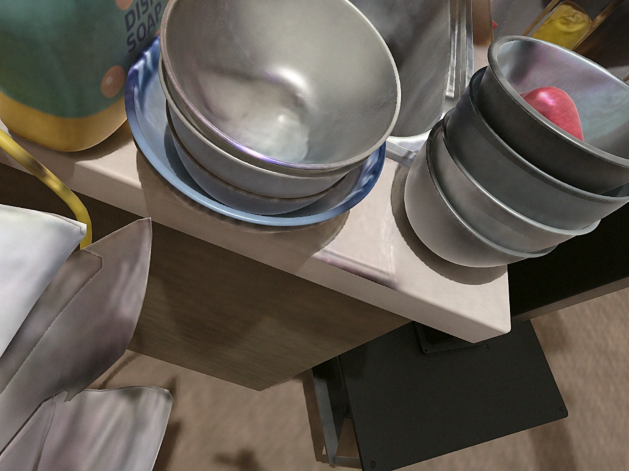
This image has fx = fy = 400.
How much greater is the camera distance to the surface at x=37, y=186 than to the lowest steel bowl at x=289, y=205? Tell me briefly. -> Close to 13.1 cm.
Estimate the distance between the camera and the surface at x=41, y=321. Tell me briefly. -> Looks like 14.2 cm.
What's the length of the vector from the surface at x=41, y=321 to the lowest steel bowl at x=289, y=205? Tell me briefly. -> About 14.5 cm.
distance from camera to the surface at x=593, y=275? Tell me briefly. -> 56.2 cm, roughly.
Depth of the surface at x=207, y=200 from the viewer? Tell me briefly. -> About 23.3 cm.
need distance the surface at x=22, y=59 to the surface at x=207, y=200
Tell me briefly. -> Approximately 11.9 cm.
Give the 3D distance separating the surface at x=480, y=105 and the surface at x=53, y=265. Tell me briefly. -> My estimate is 26.7 cm.
